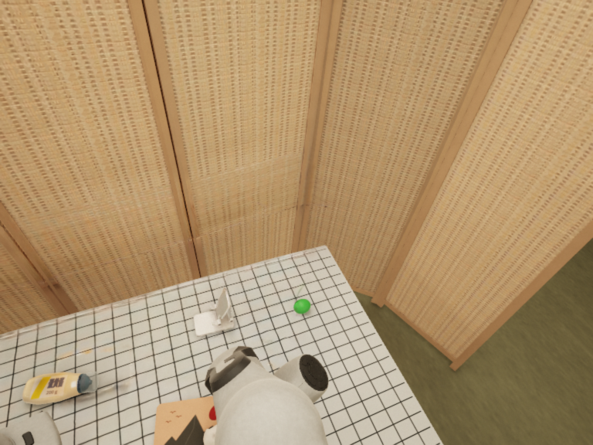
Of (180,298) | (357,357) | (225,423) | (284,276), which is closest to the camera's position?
(225,423)

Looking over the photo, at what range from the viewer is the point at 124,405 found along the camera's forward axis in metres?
0.861

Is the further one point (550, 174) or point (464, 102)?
point (464, 102)

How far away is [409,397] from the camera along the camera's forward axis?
92.4 cm

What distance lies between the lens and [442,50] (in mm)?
1046

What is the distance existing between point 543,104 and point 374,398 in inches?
36.23

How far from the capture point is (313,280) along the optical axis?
3.802 feet

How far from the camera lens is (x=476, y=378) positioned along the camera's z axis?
171.2cm

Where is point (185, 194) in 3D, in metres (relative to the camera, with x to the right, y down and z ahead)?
(-0.390, -0.099, 1.238)

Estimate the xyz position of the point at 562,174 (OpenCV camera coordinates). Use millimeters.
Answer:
(767, -139, 1015)

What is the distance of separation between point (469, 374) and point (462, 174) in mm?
1061

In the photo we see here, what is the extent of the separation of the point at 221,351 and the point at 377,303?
3.869ft

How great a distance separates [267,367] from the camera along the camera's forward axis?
3.121 feet

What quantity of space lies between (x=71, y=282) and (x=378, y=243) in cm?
126.3

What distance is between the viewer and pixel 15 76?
793 mm

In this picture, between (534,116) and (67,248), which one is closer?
(534,116)

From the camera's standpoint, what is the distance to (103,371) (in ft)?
2.994
